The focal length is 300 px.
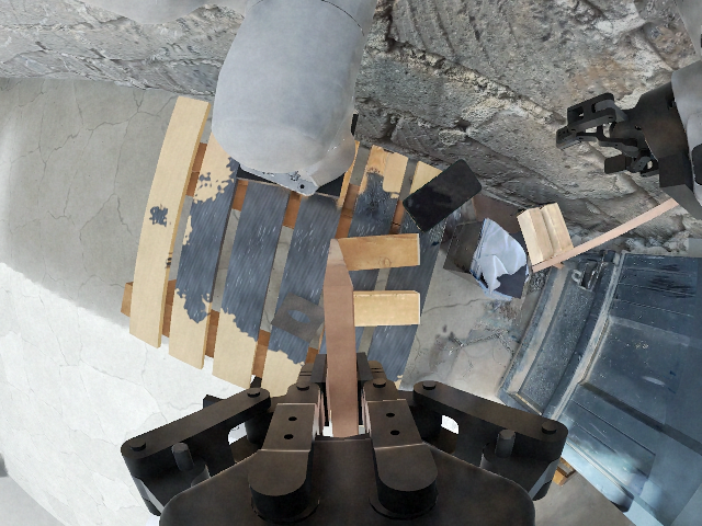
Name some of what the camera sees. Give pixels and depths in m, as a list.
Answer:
- dark rectangular block [466, 232]: 0.911 m
- torn sheets [516, 282]: 0.813 m
- black smartphone [428, 215]: 0.592 m
- crumpled whitish sheet [493, 244]: 0.800 m
- dark sandpaper sheet [294, 304]: 0.598 m

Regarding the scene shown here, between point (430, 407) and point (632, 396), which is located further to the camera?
point (632, 396)

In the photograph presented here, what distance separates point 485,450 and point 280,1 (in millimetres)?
274

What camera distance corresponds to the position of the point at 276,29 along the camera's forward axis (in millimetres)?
158

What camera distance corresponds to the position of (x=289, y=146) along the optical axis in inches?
7.41

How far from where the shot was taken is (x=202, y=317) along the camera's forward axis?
0.59 m

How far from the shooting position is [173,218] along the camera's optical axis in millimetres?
574

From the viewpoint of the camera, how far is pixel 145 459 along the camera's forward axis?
55 mm

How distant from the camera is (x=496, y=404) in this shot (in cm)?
8.3

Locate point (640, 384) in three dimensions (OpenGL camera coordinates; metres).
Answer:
(0.756, -0.317, -0.487)

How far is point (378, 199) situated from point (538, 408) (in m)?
0.90

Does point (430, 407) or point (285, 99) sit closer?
point (430, 407)

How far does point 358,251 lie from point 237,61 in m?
0.41

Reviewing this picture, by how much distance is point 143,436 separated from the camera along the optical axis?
0.06 metres

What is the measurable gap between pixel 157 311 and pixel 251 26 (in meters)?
0.62

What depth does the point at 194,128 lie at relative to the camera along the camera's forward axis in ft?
1.82

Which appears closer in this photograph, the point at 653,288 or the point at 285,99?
the point at 285,99

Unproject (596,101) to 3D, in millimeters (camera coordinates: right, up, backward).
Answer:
(221, 146, -182)
